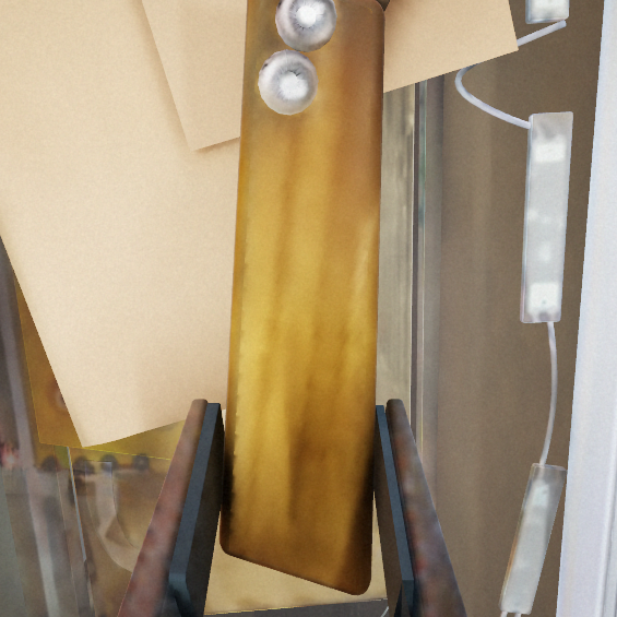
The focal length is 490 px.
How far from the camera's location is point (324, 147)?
10.4 centimetres

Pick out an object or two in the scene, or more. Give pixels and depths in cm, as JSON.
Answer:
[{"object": "paint scraper", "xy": [325, 61], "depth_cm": 10.1}]

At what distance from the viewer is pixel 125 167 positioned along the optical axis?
165mm

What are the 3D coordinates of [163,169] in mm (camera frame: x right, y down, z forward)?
(-49, -46, 165)

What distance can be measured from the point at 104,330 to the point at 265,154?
0.103m

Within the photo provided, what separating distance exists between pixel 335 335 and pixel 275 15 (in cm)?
6.7

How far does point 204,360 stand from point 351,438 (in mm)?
78

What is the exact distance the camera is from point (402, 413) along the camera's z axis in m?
0.115

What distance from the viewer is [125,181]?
165 mm

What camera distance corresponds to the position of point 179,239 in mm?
169

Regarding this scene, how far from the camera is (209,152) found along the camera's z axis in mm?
164

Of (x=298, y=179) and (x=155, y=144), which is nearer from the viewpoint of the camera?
(x=298, y=179)

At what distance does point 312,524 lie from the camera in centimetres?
11.9

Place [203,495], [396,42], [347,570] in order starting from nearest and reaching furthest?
[203,495] → [347,570] → [396,42]

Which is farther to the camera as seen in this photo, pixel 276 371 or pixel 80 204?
pixel 80 204

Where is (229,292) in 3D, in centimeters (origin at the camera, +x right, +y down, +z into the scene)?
(-2.8, -0.6, 17.2)

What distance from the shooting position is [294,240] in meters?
0.107

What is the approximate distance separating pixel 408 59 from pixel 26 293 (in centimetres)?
15.0
